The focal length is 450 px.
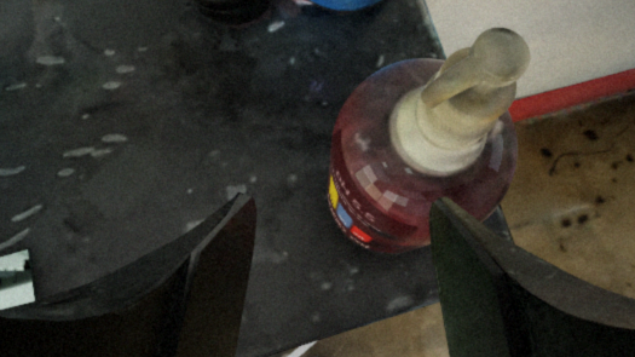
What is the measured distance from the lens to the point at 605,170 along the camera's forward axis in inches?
56.80

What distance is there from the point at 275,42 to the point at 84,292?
34.5 cm

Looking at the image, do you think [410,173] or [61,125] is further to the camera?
[61,125]

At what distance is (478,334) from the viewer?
3.88 inches

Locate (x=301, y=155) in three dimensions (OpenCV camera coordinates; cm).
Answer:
(-1.3, -1.9, 37.0)

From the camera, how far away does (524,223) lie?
1.395 metres

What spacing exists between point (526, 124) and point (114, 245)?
4.756 feet

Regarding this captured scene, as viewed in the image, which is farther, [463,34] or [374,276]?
[463,34]

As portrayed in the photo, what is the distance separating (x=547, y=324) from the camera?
0.070m

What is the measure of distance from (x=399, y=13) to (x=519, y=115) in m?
1.178

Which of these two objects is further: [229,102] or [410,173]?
[229,102]

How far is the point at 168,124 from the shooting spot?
14.77 inches

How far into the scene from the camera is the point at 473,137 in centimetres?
17.3

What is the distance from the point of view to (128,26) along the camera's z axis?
1.299 feet

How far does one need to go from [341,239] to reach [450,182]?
0.164 m

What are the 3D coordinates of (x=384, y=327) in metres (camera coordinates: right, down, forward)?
(0.197, 0.438, 1.313)

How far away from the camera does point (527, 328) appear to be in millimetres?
78
